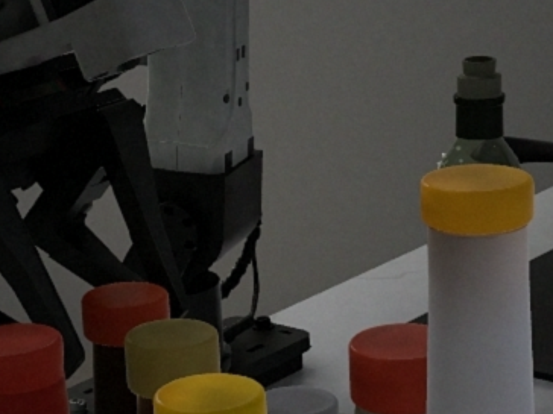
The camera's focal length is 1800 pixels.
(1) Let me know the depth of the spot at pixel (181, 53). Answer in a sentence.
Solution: The z-distance from the camera to the spot at pixel (181, 53) is 1.050 m.
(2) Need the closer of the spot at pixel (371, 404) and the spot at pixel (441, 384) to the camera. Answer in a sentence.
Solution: Depth-wise, of the spot at pixel (371, 404) and the spot at pixel (441, 384), the nearer is the spot at pixel (441, 384).
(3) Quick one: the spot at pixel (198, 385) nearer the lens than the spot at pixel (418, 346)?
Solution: yes
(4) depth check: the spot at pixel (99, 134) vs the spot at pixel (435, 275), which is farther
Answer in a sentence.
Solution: Checking the spot at pixel (99, 134) against the spot at pixel (435, 275), the farther from the camera turns out to be the spot at pixel (99, 134).
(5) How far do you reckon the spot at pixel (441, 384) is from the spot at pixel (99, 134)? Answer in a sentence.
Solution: The real-world distance between the spot at pixel (441, 384) and the spot at pixel (99, 134) is approximately 0.203 m.
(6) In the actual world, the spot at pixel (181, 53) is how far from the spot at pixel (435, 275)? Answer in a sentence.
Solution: Going straight from the spot at pixel (181, 53) to the spot at pixel (435, 275) covers 0.591 m.
